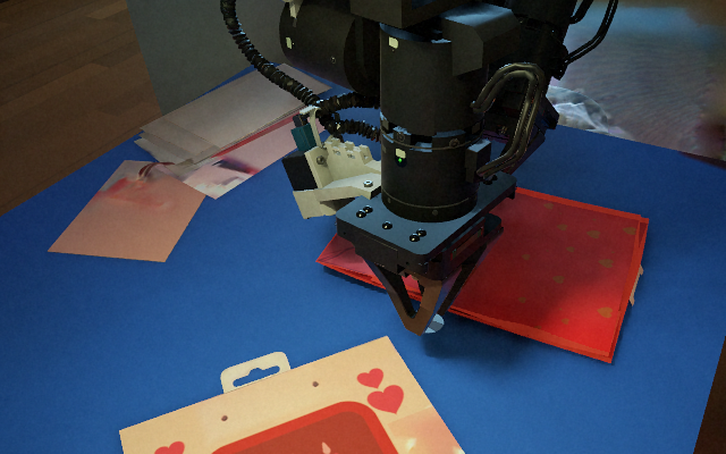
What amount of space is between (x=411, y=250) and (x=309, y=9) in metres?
0.148

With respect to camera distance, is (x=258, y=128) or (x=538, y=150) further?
(x=258, y=128)

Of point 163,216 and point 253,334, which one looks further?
point 163,216

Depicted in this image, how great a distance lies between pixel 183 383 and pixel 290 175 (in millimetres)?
163

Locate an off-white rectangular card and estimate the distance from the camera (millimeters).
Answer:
(225, 116), 764 millimeters

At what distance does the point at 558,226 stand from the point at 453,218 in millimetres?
236

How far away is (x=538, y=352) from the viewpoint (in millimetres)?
479

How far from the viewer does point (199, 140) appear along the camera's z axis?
2.390 feet

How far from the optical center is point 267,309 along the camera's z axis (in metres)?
0.526

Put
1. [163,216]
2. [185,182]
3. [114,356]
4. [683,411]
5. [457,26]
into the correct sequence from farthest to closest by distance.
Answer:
[185,182] → [163,216] → [114,356] → [683,411] → [457,26]

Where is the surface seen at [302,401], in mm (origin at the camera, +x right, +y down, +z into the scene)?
(-40, 116, 450)

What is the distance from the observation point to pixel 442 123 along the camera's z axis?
1.131 feet

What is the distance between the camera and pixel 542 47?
546 millimetres

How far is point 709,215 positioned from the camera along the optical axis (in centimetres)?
59.5

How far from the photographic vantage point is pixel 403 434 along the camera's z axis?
42.8 cm

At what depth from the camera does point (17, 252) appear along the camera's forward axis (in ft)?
1.953

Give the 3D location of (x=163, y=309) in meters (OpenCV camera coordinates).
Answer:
(-0.156, 0.064, 0.531)

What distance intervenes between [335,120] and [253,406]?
196mm
